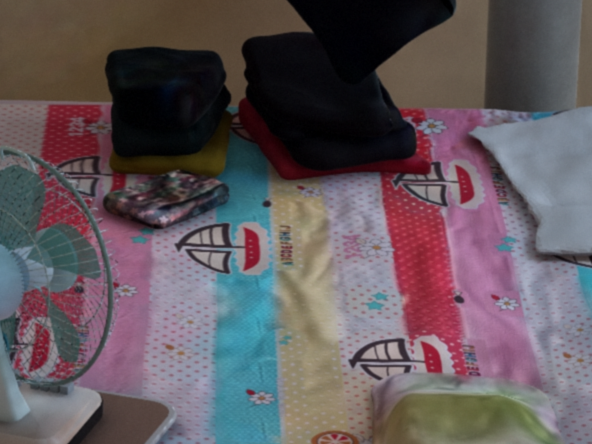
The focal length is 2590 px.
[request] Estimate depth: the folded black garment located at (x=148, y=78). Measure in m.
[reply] 4.44
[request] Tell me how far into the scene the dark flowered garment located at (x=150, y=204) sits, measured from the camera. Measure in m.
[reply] 4.28
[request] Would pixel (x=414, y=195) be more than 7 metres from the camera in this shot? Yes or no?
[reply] no
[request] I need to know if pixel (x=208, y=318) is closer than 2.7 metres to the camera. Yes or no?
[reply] no
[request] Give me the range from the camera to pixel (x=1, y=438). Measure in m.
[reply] 3.50
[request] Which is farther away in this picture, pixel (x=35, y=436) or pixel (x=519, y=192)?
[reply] pixel (x=519, y=192)
